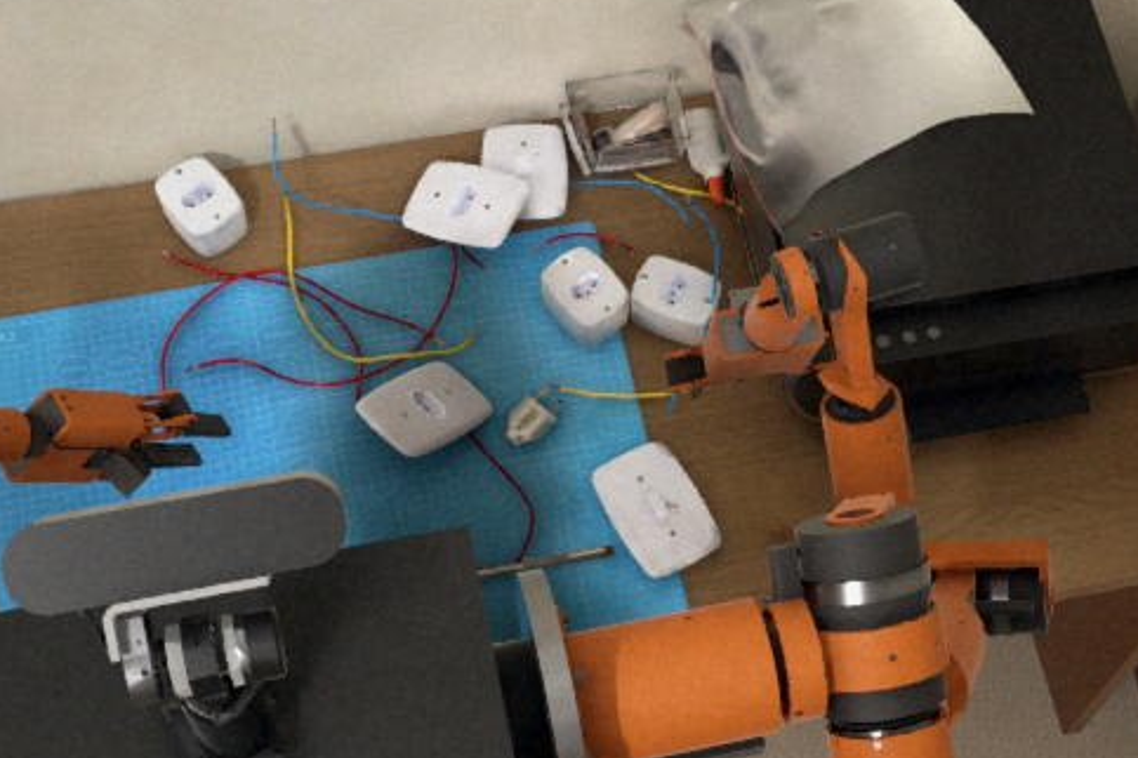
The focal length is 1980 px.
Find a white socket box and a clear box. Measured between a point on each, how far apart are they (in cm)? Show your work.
White socket box: pixel (573, 281), depth ≈ 189.8 cm
Clear box: pixel (611, 161), depth ≈ 198.5 cm
Offset across the image ≈ 13.3 cm
Depth offset = 198.5 − 189.8 = 8.7 cm
Straight-line distance = √(offset across the image² + depth offset²) = √(13.3² + 8.7²) = 15.9 cm
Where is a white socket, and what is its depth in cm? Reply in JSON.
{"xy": [441, 410], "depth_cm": 185.2}
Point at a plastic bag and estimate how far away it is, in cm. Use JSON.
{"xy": [781, 109], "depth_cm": 184.2}
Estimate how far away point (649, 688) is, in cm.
112.3
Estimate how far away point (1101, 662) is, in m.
2.388
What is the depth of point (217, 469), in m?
1.840
